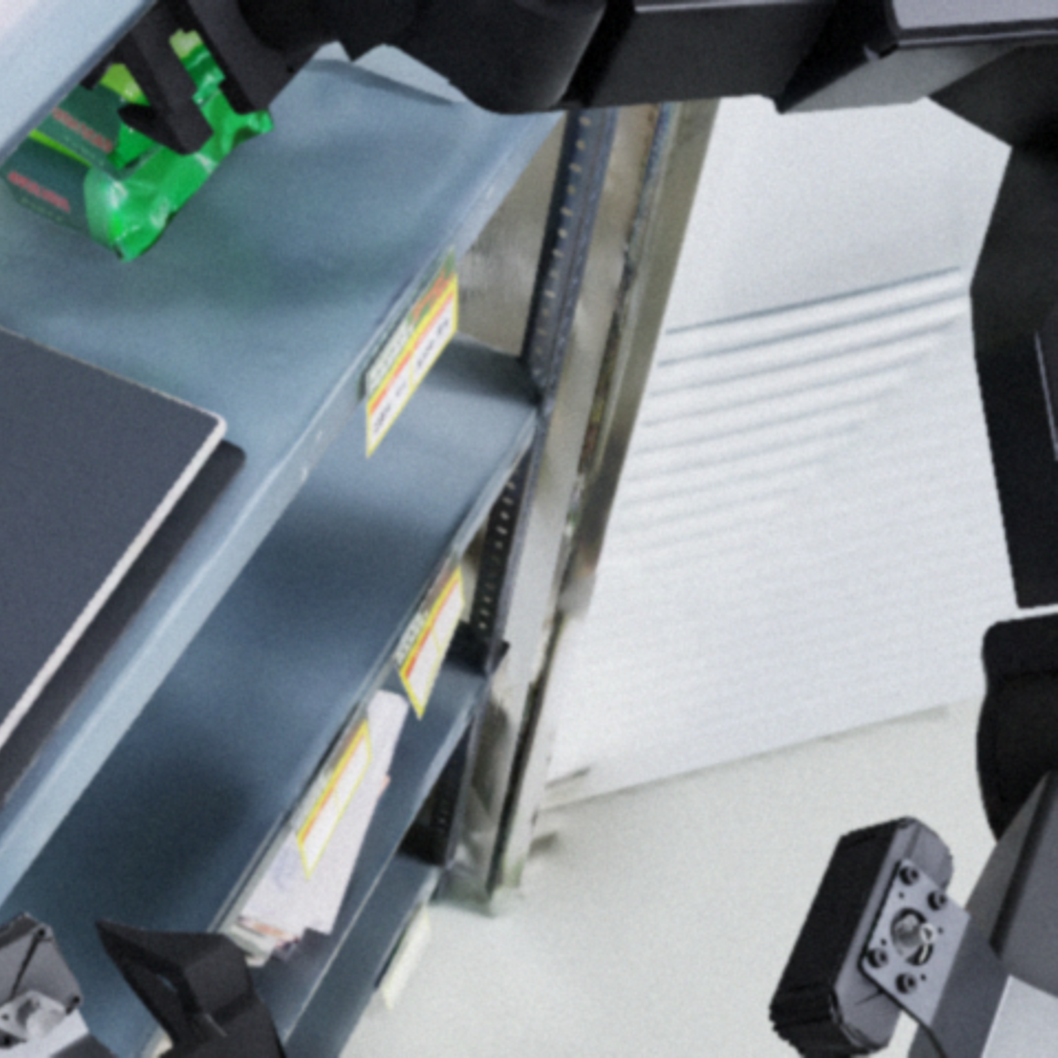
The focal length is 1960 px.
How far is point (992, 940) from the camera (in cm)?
76.3
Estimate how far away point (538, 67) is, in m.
0.809
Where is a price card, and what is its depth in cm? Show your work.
Pixel: (426, 633)
Endpoints: (405, 690), (458, 553)
Apparent span = sqrt((458 - 405)^2 + (690 - 553)^2) = 147 px
Actual span: about 10.7 cm
Distance from the camera = focal length * actual span / apparent span = 1960 * 10.7 / 147 = 142.7 cm
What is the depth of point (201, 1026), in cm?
58.1
